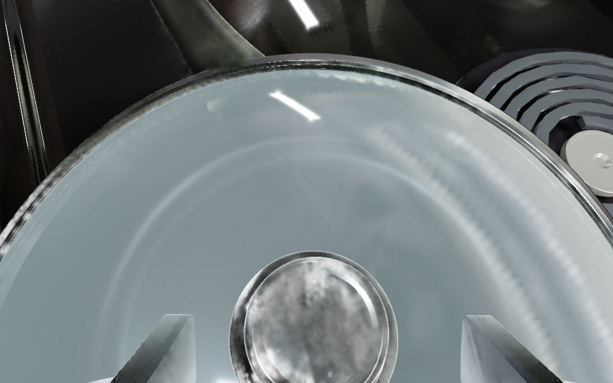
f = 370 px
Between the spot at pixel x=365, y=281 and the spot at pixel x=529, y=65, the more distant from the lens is the spot at pixel x=529, y=65.
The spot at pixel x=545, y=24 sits 32 centimeters from the camera.
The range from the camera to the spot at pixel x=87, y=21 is 31 centimeters.
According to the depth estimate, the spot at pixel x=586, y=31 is 31 centimeters from the camera.
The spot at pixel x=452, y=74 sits 29 centimeters from the camera.
